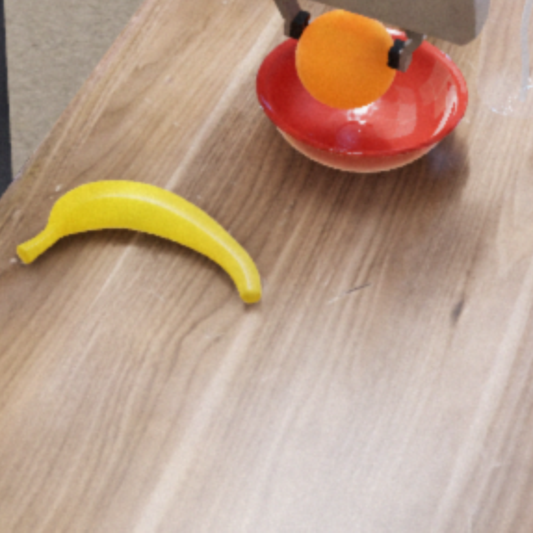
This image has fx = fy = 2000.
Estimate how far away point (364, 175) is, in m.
1.543
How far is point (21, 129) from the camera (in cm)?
289.0
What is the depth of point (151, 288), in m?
1.427
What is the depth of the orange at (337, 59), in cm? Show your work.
Real size: about 7.0 cm
Endpoints: (295, 59), (387, 59)
Apparent size = 387 - 295 = 92 px
Depth = focal length * real size / apparent size = 2000 * 7.0 / 92 = 152.2 cm
